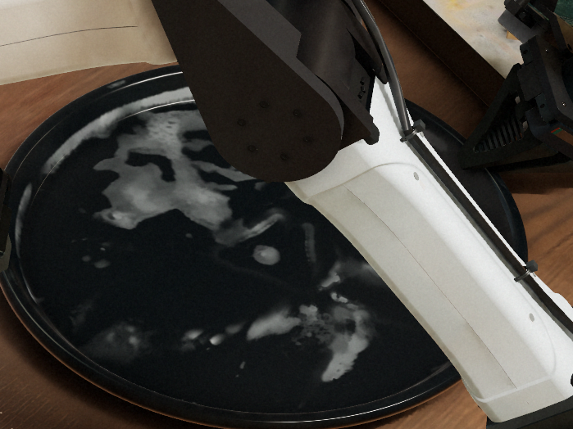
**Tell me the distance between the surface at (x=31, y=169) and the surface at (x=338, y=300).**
0.23 m

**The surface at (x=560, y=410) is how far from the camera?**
1.08 m

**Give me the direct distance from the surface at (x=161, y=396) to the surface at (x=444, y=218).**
0.30 m

